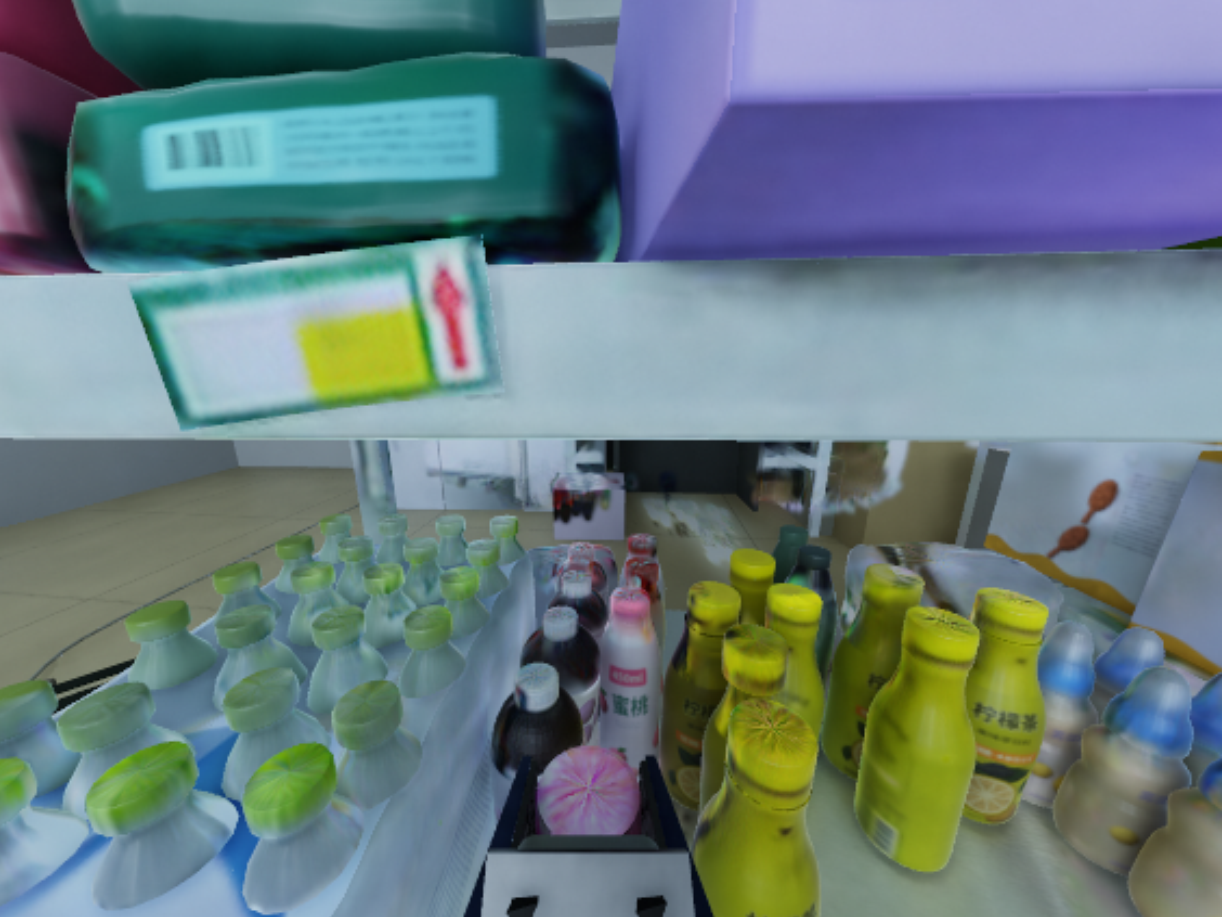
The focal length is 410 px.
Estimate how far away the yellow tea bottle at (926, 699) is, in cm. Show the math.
Physical size ≈ 21.0 cm
Edge pixels: (901, 864), (941, 609)
Size in pixels = √((941 − 901)² + (864 − 609)²) = 258 px
Distance = focal length × physical size / size in pixels = 410 × 21.0 / 258 = 33.4 cm
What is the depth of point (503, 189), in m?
0.105
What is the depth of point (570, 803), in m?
0.133
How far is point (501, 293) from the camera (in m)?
0.110
